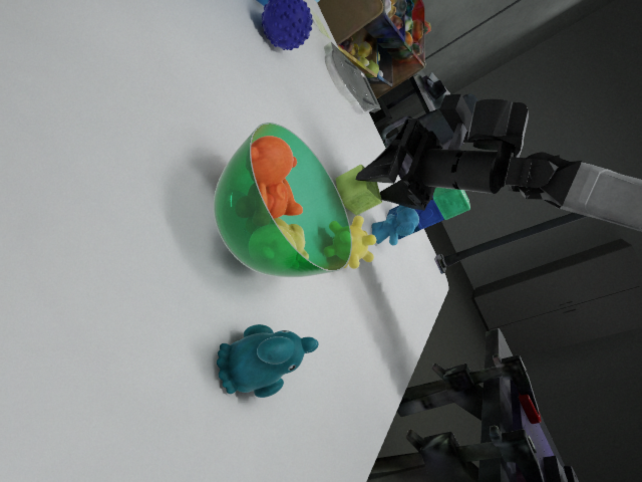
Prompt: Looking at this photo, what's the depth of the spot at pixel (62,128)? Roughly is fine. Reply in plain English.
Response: Maybe 28 cm.

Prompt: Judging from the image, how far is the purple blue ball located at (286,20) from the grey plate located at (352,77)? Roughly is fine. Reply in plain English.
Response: Approximately 40 cm.

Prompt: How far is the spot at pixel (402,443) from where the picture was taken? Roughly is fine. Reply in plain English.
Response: About 206 cm from the camera.

